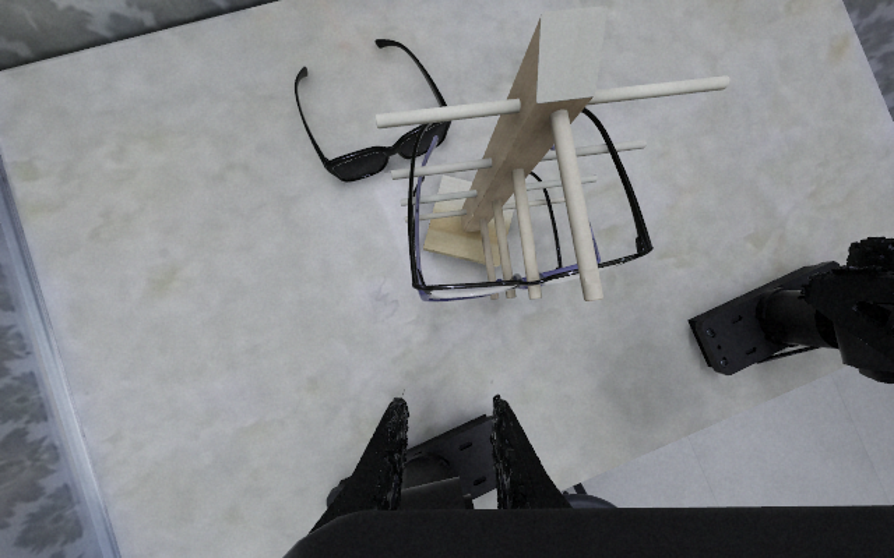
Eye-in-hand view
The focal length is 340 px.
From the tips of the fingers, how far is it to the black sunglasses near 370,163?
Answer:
That's about 12.9 inches.
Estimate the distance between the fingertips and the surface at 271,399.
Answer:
The fingertips are 13.4 inches from the surface at 271,399.
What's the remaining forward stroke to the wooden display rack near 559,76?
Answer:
Around 3.3 inches to go.
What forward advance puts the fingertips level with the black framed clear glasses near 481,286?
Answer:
3.1 inches or so.
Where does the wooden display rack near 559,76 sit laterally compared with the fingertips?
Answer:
Close to 1.7 inches to the right.
